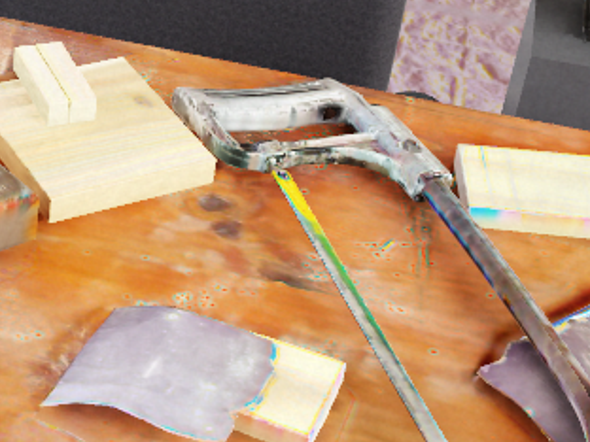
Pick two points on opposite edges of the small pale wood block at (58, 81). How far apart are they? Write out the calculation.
Real size: about 3.7 cm
Edge pixels: (30, 98), (77, 70)
Size in pixels = sqrt((77 - 30)^2 + (98 - 70)^2) = 55 px
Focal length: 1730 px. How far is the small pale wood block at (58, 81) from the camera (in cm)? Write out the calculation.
Distance from the camera = focal length * real size / size in pixels = 1730 * 3.7 / 55 = 116.4 cm
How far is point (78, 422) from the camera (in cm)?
95.9
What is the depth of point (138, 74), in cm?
125.0
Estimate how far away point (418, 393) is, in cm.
99.8
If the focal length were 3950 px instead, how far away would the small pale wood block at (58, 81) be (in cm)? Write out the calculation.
Distance from the camera = focal length * real size / size in pixels = 3950 * 3.7 / 55 = 265.7 cm
